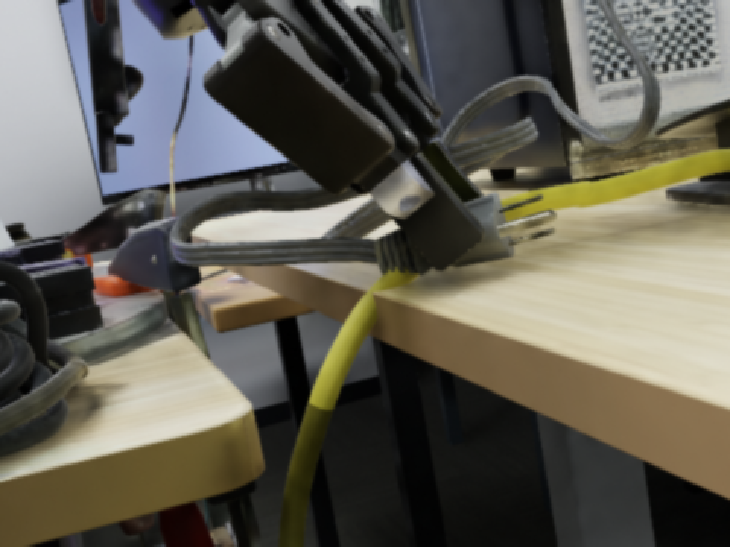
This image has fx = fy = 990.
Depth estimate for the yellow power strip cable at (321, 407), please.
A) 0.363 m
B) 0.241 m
A
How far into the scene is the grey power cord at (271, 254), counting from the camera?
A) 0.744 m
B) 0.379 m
B
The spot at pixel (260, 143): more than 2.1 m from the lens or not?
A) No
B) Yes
A
